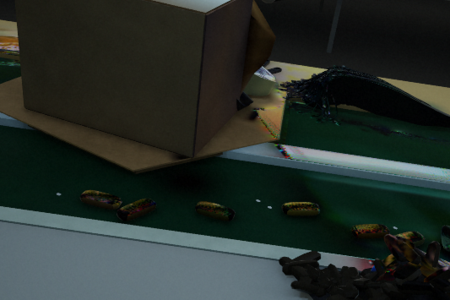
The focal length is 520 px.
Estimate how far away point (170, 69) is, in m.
1.28
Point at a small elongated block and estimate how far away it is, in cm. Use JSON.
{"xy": [149, 206], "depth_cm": 118.9}
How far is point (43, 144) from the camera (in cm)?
138.8
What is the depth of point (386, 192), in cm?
142.2
